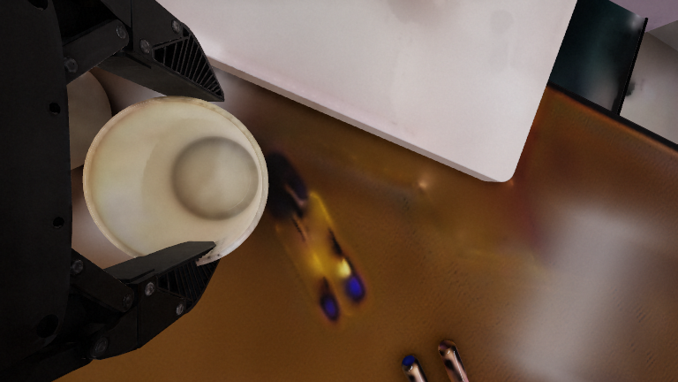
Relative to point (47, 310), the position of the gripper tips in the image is higher.
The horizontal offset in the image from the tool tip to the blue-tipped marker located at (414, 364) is 137 millimetres to the right.
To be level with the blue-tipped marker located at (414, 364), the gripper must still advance 90 millimetres.
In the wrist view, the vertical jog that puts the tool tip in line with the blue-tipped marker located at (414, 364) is 164 millimetres down.
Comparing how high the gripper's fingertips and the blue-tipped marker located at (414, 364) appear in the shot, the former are higher.
